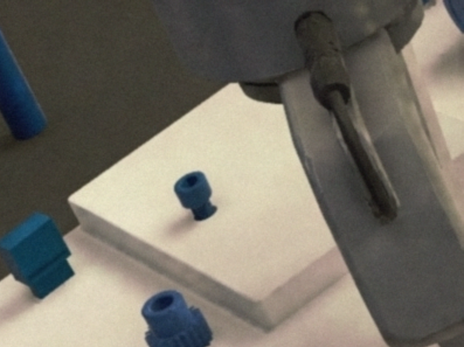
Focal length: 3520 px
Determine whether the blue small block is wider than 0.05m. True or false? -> False.
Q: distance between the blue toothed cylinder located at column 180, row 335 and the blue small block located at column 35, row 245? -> 0.1m.
